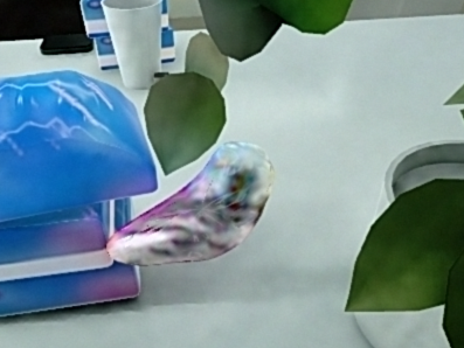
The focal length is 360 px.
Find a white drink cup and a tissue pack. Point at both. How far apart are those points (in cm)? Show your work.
White drink cup: at (130, 22), depth: about 50.2 cm
Tissue pack: at (7, 174), depth: about 20.2 cm
Offset across the image: about 24.8 cm
Depth offset = 50.2 - 20.2 = 30.0 cm
Total distance = sqrt(offset across the image^2 + depth offset^2) = sqrt(24.8^2 + 30.0^2) = 38.9 cm
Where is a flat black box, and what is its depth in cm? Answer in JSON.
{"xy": [85, 44], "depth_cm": 69.2}
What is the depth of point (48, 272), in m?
0.26
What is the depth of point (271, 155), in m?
0.45
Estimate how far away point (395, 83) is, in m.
0.58
